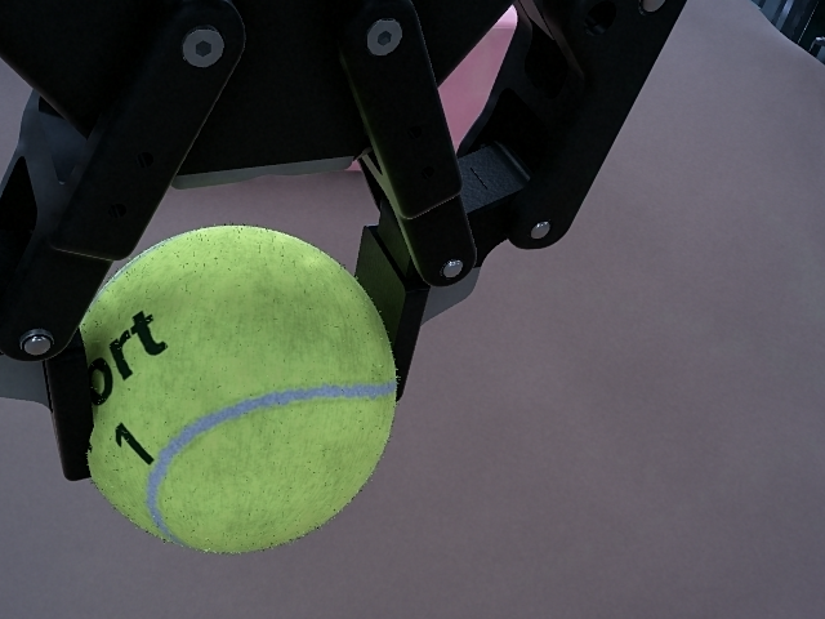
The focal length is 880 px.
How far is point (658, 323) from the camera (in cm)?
54.3
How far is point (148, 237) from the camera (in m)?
0.53
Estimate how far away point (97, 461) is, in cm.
16.4
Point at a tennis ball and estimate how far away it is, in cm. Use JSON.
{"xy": [291, 388], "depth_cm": 15.7}
